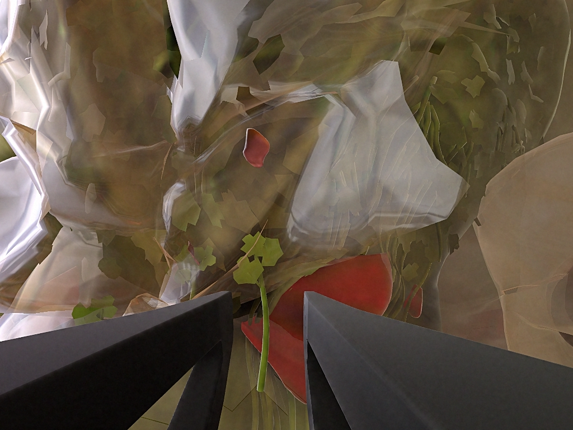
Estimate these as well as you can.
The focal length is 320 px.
how far ahead along the gripper direction is the green long stem sprig
(in inches)

Approx. 0.5 in.

Find: distance between gripper tips and the spot at pixel column 236, row 306. (in inches)

About 1.0 in from the spot at pixel column 236, row 306.

Relative to the gripper's current aim, how far over and up or down is the green long stem sprig, in inches?

Just 0.1 in to the left and 1.0 in down.

